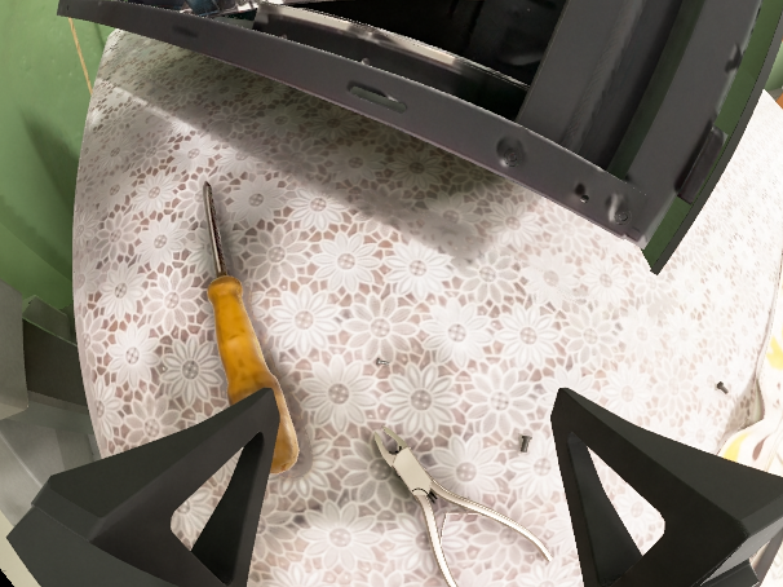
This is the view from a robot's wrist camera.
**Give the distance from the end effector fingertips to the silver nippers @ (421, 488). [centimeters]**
about 6.4 centimeters

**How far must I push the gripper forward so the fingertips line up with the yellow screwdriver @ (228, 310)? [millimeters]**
about 51 millimeters

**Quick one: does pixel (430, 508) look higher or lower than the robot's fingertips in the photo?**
lower

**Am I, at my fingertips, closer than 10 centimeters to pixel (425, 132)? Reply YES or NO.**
YES

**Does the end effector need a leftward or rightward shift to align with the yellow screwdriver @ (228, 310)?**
left

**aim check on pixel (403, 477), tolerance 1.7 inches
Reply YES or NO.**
NO

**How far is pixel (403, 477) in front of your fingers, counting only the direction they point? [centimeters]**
about 1.5 centimeters

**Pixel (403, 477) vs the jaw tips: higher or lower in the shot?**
lower

